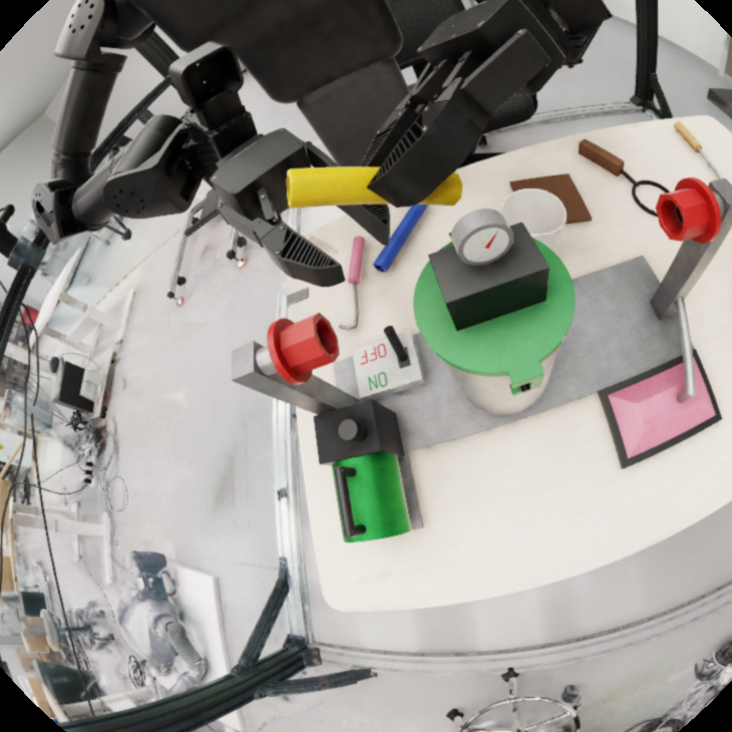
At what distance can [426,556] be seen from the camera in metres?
0.320

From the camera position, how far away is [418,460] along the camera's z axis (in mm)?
361

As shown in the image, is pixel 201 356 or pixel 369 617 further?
pixel 201 356

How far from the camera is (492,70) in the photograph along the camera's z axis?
0.364ft

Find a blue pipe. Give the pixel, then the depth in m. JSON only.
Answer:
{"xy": [387, 261], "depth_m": 0.449}

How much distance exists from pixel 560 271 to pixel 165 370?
6.504 feet

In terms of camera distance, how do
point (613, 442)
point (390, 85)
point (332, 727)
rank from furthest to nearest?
point (332, 727) > point (390, 85) > point (613, 442)

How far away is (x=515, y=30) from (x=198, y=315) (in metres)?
1.918

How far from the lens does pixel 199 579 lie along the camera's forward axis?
3.621 ft

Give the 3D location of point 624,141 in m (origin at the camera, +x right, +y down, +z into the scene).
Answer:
(0.450, -0.389, 0.359)

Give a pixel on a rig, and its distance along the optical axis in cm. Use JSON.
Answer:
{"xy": [375, 398], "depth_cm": 40.0}

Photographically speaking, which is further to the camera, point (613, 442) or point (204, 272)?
point (204, 272)

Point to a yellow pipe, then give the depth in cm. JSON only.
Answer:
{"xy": [304, 180], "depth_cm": 15.2}

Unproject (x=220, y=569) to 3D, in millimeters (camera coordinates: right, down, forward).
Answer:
(-614, 854, 1125)

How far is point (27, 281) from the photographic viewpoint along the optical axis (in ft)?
1.350

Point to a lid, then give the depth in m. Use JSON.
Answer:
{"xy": [515, 305], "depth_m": 0.192}

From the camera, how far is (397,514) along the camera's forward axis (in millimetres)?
294

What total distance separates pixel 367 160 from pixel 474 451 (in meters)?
0.296

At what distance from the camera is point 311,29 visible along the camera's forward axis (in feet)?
0.919

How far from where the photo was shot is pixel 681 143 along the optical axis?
0.304m

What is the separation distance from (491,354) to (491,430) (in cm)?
17.1

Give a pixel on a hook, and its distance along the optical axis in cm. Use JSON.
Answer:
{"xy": [357, 264], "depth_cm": 47.2}
